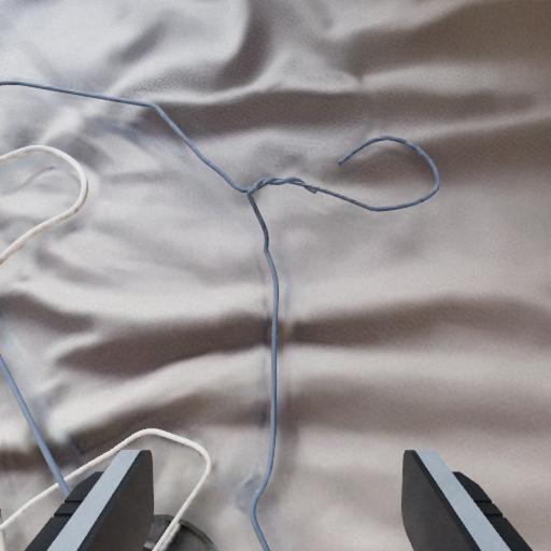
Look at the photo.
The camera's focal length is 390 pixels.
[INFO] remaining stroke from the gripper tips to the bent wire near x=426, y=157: 12.0 cm
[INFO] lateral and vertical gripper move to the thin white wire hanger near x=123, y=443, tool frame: left 6.5 cm, then down 2.4 cm
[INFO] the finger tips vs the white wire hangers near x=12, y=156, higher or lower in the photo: lower
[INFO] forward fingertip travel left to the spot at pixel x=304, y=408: 8.2 cm
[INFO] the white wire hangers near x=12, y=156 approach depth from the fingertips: 11.3 cm
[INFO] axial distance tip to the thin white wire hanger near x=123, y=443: 6.2 cm
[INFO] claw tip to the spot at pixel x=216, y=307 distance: 10.4 cm
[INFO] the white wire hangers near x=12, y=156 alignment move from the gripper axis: left 13.6 cm, then up 10.4 cm
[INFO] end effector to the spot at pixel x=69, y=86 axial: 14.3 cm
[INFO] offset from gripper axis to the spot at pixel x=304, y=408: right 1.3 cm, then down 1.7 cm
